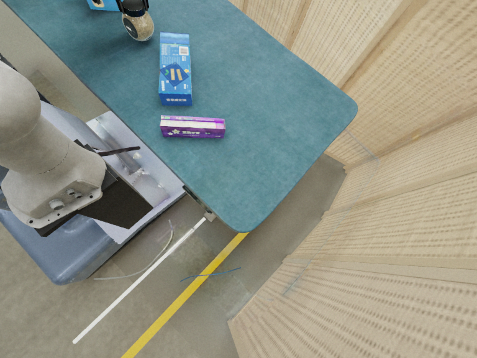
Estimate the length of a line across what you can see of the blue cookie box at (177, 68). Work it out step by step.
Physical size ≈ 9.7 cm
Opposite edges: (159, 68), (190, 68)
Apparent size = 190 - 159 = 31 px
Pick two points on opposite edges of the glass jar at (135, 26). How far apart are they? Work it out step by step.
Physical size ≈ 10.0 cm
Opposite edges: (124, 27), (153, 25)
Apparent size = √((153 - 124)² + (27 - 25)²) = 29 px
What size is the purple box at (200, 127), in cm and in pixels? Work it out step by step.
Physical size ≈ 18.8 cm
Opposite edges: (159, 125), (225, 129)
Apparent size = √((225 - 159)² + (129 - 125)²) = 66 px
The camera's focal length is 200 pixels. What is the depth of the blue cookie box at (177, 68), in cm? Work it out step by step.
Distance from the camera = focal length · physical size / apparent size = 200 · 9.7 / 31 = 62.6 cm
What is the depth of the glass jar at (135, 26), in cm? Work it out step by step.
Distance from the camera = focal length · physical size / apparent size = 200 · 10.0 / 29 = 69.0 cm
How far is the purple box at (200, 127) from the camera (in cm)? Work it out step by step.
Distance from the camera = focal length · physical size / apparent size = 200 · 18.8 / 66 = 57.0 cm
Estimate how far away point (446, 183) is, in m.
0.705
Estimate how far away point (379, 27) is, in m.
0.872
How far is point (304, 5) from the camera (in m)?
1.146
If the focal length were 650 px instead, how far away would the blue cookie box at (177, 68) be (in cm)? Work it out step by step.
Distance from the camera = focal length · physical size / apparent size = 650 · 9.7 / 31 = 203.4 cm
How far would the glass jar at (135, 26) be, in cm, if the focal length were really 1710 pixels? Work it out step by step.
Distance from the camera = focal length · physical size / apparent size = 1710 · 10.0 / 29 = 589.7 cm
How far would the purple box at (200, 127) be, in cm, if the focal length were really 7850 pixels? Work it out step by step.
Distance from the camera = focal length · physical size / apparent size = 7850 · 18.8 / 66 = 2236.1 cm
